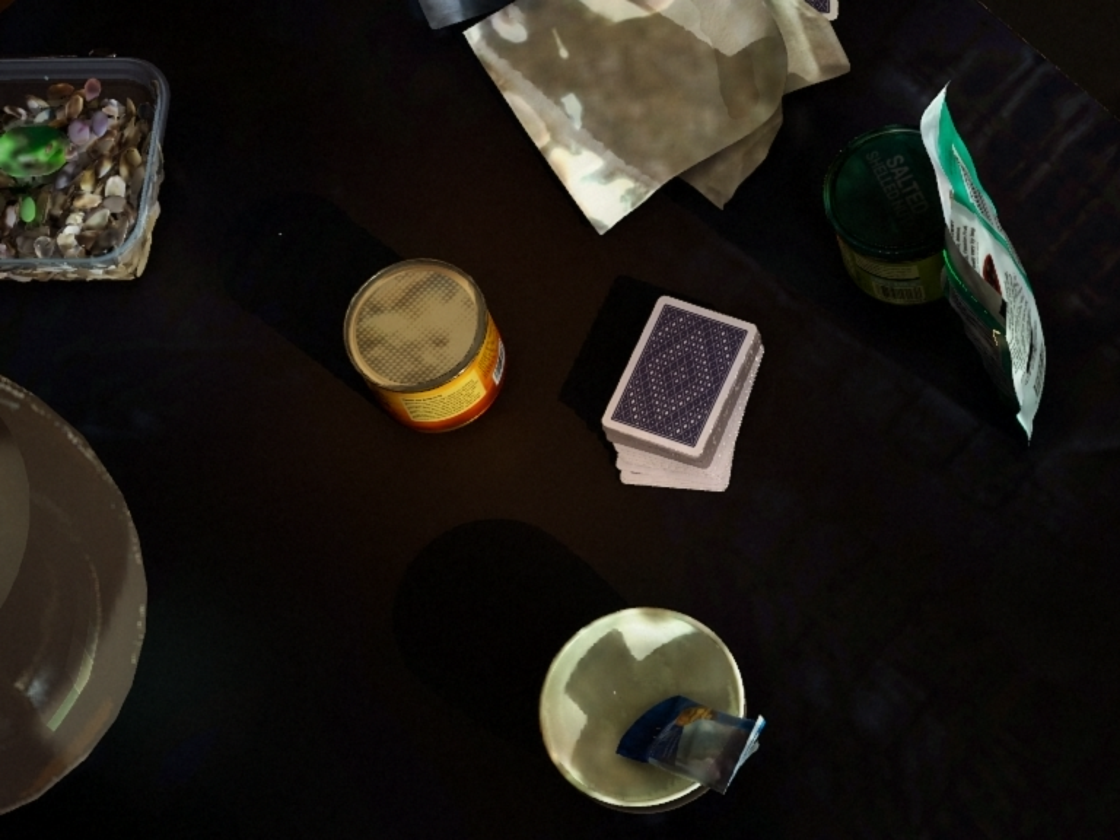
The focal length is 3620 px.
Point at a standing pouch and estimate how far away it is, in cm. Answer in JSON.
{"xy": [977, 236], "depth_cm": 197.6}
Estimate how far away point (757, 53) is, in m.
2.19
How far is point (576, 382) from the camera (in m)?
2.14
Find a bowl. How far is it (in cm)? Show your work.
Pixel: (635, 677)
Endpoints: (593, 800), (685, 615)
Apparent size = sqrt((685 - 593)^2 + (800 - 615)^2) = 207 px
Real size: about 11.5 cm
Distance from the camera = focal length * real size / apparent size = 3620 * 11.5 / 207 = 201.1 cm
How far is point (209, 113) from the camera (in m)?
2.25
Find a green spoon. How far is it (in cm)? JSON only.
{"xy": [15, 143], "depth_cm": 220.3}
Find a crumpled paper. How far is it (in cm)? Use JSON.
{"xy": [616, 140], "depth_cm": 218.4}
